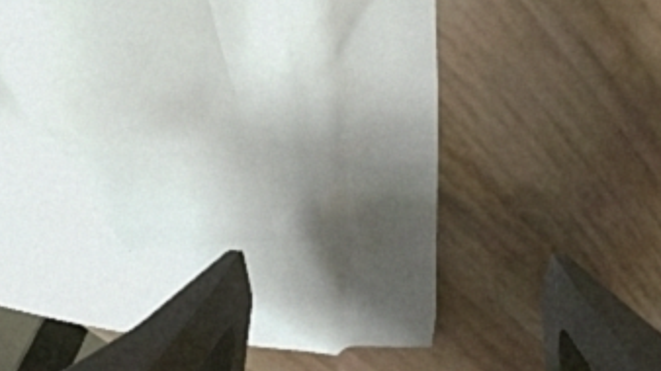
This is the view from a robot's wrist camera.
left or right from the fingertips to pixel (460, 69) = right
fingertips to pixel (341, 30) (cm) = 4.9
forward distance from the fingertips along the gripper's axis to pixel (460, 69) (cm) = 3.1
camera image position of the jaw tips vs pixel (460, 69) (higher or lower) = lower
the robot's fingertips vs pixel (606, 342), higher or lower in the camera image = higher
